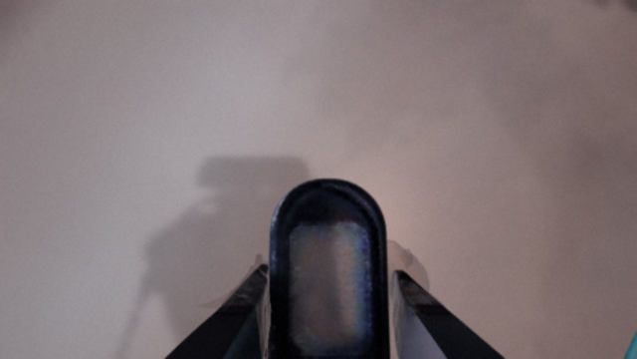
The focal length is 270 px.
Straight-line distance, the surface at <189, 244> to the surface at <485, 306>? Tell me briefly.

Close to 23.6 centimetres.

Along the viewing direction, how far away is the surface at <390, 174>? Tell me briefly.

Its depth is about 22.3 centimetres.

Judging from the image, how far is the surface at <390, 174> from the surface at <8, 157>? Tell me briefly.

Best guess: 31.1 centimetres.

